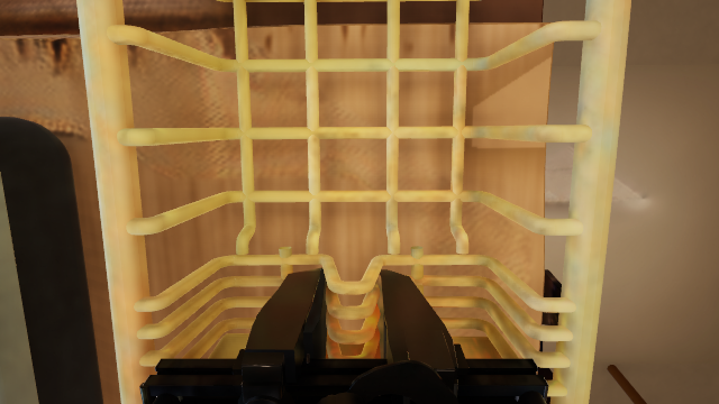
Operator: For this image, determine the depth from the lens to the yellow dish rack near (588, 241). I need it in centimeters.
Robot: Around 10.7 centimeters.
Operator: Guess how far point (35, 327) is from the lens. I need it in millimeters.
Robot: Close to 142 millimeters.
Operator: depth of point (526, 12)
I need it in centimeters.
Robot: I'd say 17.4 centimeters.
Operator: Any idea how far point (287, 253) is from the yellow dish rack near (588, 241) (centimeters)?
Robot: Estimated: 9.5 centimeters.
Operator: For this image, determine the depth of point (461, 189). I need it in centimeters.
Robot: It's roughly 15.7 centimeters from the lens.
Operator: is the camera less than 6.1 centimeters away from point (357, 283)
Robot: No
